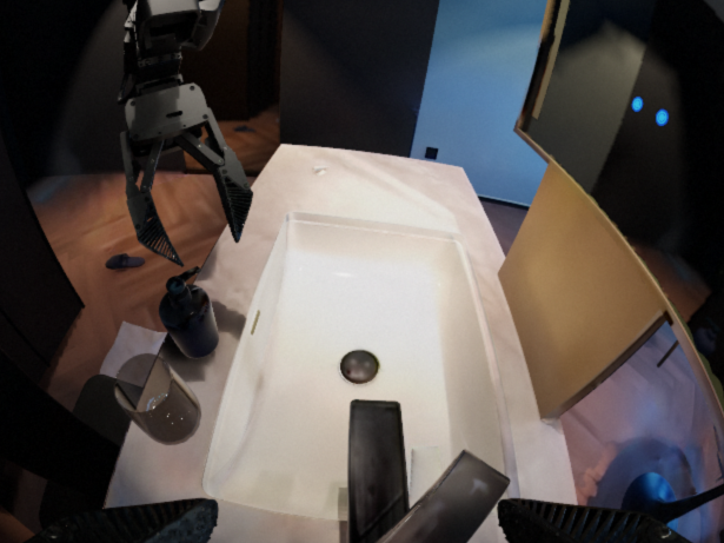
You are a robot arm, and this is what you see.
Looking at the dark drain plug at [362, 366] and the dark tap lever at [476, 488], the camera sits closer to the dark tap lever.
The scene depth at the dark slipper at [124, 262] is 150 cm.
The stemless drinking glass at [144, 390] appears at a camera distance of 30 cm.
The camera sees point [353, 436] at a depth of 22 cm.
The range from the camera to point [717, 282] is 14 cm.
